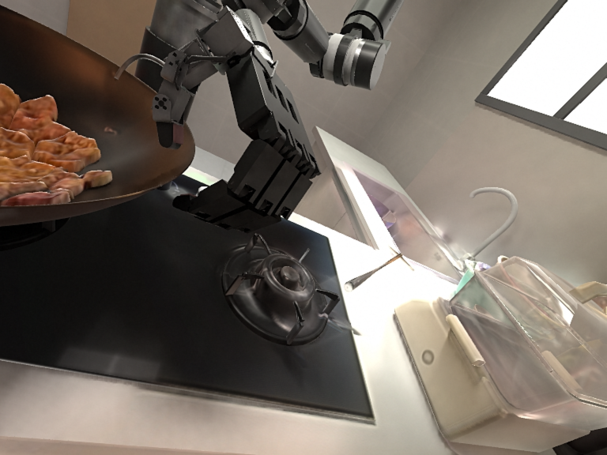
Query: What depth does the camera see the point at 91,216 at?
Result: 422 millimeters
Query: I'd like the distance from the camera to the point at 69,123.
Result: 424 millimeters
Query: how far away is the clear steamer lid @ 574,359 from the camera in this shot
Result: 370 millimeters
